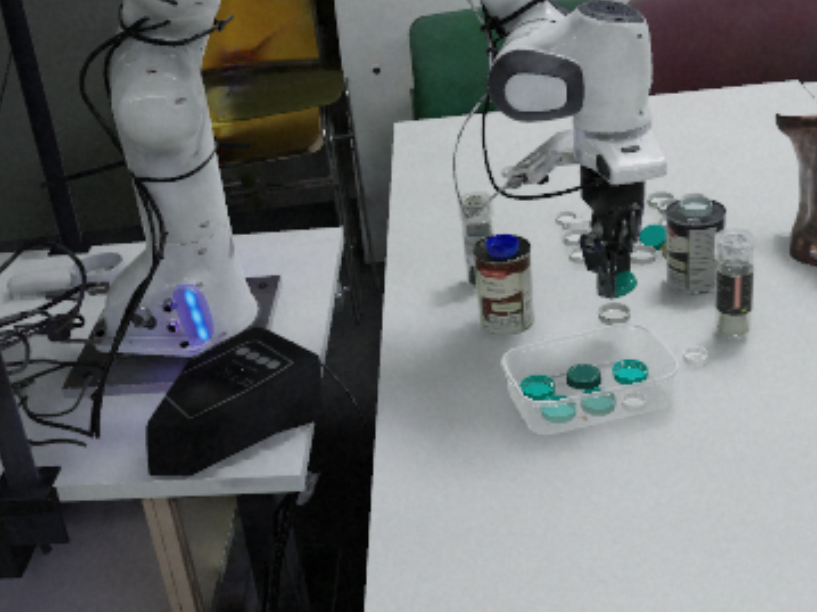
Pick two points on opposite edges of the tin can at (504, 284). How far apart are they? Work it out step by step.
Physical size ~ 7.2 cm
Edge pixels: (475, 287), (532, 282)
Apparent size = sqrt((532 - 475)**2 + (287 - 282)**2) = 57 px
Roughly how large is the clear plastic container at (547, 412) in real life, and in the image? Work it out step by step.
Physical size ~ 19.4 cm
Edge pixels: (509, 396), (675, 357)
Apparent size = sqrt((675 - 509)**2 + (396 - 357)**2) = 171 px
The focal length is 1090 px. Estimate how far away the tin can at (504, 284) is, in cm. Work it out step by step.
Distance from the camera = focal length * physical size / apparent size = 1090 * 7.2 / 57 = 137.7 cm
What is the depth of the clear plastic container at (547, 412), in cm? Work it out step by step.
Distance from the camera = focal length * physical size / apparent size = 1090 * 19.4 / 171 = 123.7 cm
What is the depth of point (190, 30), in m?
1.311
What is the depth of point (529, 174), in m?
1.257
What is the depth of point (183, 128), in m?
1.225
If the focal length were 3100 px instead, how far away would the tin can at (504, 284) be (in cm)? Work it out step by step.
Distance from the camera = focal length * physical size / apparent size = 3100 * 7.2 / 57 = 391.6 cm
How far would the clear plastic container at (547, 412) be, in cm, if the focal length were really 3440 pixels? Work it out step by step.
Distance from the camera = focal length * physical size / apparent size = 3440 * 19.4 / 171 = 390.3 cm
